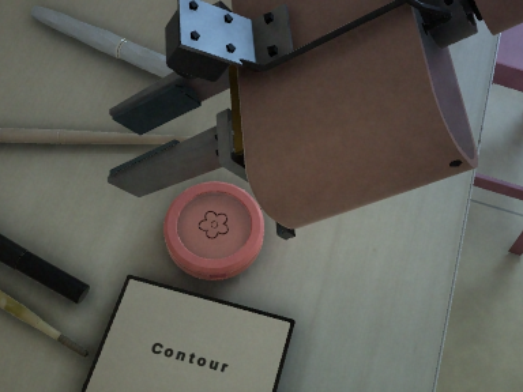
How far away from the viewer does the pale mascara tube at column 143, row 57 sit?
43.7 centimetres.
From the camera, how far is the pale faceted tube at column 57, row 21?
44.4 centimetres.
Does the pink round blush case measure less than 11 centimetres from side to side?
Yes.
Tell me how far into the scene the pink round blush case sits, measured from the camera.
38.7 centimetres.
